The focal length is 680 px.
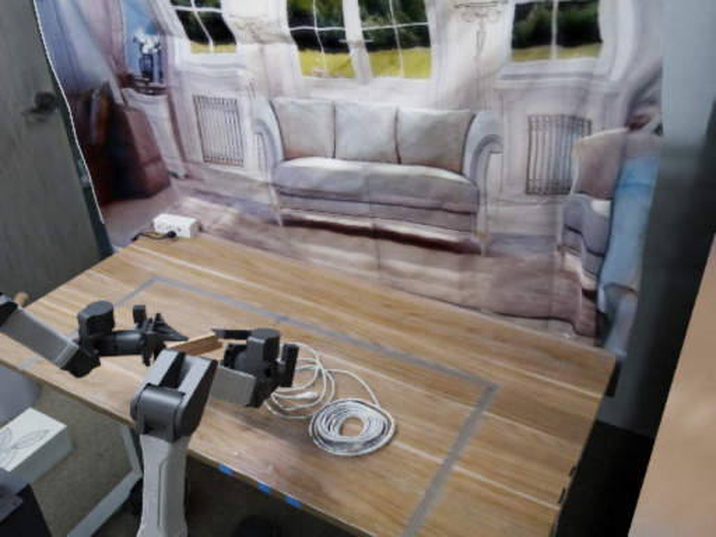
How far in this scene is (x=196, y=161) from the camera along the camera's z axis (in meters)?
2.023

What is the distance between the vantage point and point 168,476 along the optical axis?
1043 millimetres

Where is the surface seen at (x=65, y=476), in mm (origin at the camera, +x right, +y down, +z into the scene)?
(-1075, 762, 2512)

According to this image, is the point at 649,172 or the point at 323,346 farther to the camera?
the point at 323,346

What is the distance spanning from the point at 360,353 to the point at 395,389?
15.7cm

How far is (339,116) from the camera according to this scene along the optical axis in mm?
1744

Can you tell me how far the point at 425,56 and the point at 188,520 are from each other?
1714mm

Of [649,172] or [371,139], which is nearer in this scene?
[649,172]

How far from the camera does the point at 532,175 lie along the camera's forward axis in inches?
61.87

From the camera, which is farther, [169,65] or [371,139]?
[169,65]

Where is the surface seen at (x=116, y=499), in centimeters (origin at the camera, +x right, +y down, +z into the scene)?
(-83.6, 80.2, 237.1)

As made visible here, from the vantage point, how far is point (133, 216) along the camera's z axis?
2.335 metres

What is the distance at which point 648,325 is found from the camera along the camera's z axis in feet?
7.779

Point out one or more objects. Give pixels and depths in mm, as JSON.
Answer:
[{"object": "ethernet cable", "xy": [339, 414], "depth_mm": 1513}, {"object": "white power outlet box", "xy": [188, 228], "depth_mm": 2190}]

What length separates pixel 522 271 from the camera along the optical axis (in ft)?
5.650

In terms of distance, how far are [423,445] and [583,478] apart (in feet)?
4.132

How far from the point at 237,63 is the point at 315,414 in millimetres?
944

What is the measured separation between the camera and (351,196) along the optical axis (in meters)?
1.823
